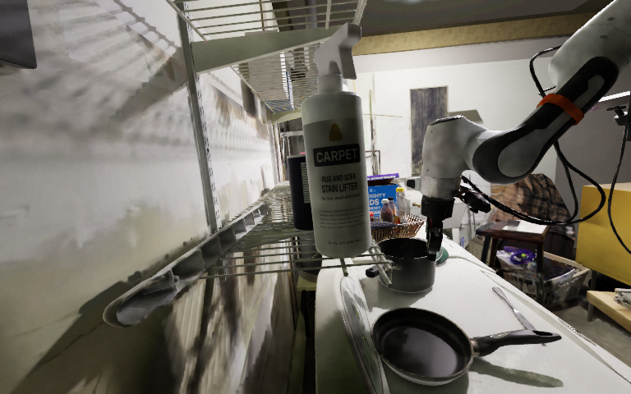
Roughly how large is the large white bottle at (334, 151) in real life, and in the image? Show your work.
Actual size ≈ 20.1 cm
Endpoints: (329, 92), (345, 258)
Apparent size = √((345 − 329)² + (258 − 92)²) = 167 px
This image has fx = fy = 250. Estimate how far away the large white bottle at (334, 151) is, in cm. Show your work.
Depth = focal length × actual size / apparent size = 250 × 20.1 / 167 = 30.1 cm
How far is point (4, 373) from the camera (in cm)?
18.0
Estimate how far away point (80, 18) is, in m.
0.265
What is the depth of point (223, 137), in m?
0.662
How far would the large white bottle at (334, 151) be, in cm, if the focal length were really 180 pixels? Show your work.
Depth = focal length × actual size / apparent size = 180 × 20.1 / 167 = 21.7 cm
